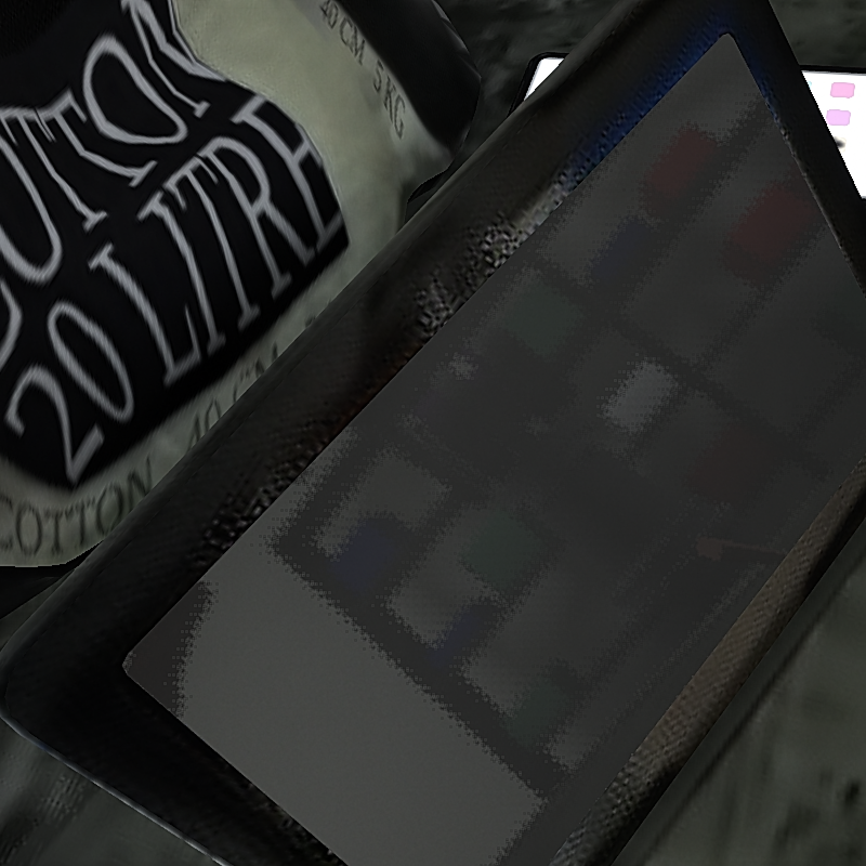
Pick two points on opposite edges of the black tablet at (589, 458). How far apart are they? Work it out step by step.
True size ≈ 24.7 cm
Edges: (209, 857), (854, 182)
Size in pixels = √((854 - 209)² + (857 - 182)²) = 934 px
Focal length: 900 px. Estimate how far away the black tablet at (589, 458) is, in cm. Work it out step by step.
Depth = focal length × true size / size in pixels = 900 × 24.7 / 934 = 23.8 cm
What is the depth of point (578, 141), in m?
0.218
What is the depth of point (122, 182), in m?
0.295
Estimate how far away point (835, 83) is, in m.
0.378
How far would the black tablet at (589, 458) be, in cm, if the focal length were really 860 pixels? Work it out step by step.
Depth = focal length × true size / size in pixels = 860 × 24.7 / 934 = 22.7 cm
